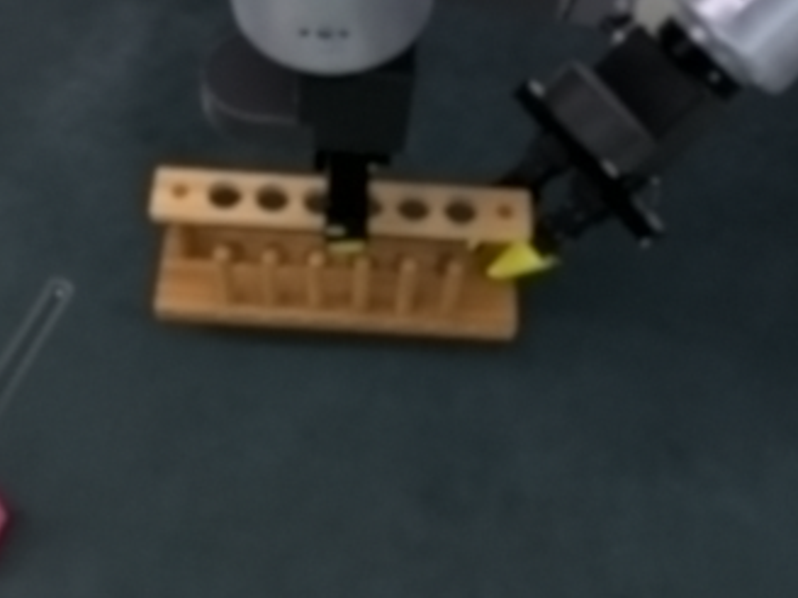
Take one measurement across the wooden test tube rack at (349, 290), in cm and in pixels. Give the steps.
Real size: about 22.6 cm
Edges: (165, 243), (493, 264)
Size in pixels = sqrt((493 - 165)^2 + (264 - 243)^2) = 329 px
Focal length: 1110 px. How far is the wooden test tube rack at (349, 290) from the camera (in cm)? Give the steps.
Distance from the camera = focal length * real size / size in pixels = 1110 * 22.6 / 329 = 76.2 cm
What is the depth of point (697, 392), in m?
0.789
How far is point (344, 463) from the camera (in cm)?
74.5
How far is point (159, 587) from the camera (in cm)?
69.6
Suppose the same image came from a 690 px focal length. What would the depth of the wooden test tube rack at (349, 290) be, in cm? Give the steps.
Distance from the camera = focal length * real size / size in pixels = 690 * 22.6 / 329 = 47.4 cm
